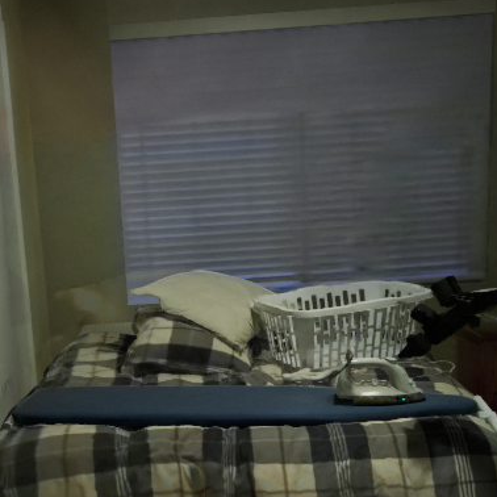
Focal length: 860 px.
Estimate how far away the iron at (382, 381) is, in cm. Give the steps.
Real size ≈ 21.6 cm
Edges: (335, 381), (412, 381)
Size in the image = 412 - 335 = 77 px
Depth = focal length · real size / size in the image = 860 · 21.6 / 77 = 241.2 cm
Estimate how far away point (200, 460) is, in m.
2.259
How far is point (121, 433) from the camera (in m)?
2.411
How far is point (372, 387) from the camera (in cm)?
245.1
